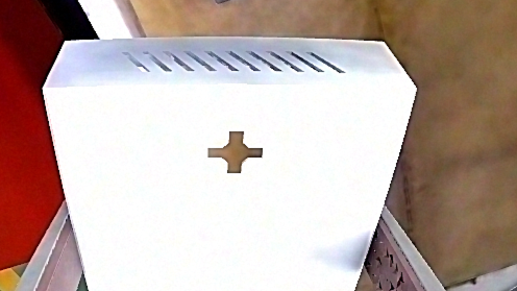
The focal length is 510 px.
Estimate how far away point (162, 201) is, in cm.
14.0
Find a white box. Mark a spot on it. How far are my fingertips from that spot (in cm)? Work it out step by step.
Where the fingertips would meet: pixel (224, 226), depth ~ 16.8 cm
White box: pixel (182, 237), depth ~ 14.9 cm
Ahead = object depth - fingertip depth = 14.9 - 16.8 = -1.9 cm
Right of the fingertips ~ -1.3 cm
Down from the fingertips ~ 0.1 cm
Distance = sqrt(ahead**2 + right**2 + down**2) = sqrt((-1.9)**2 + (-1.3)**2 + 0.1**2) = 2.3 cm
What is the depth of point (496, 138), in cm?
31.3
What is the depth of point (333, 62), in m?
0.127
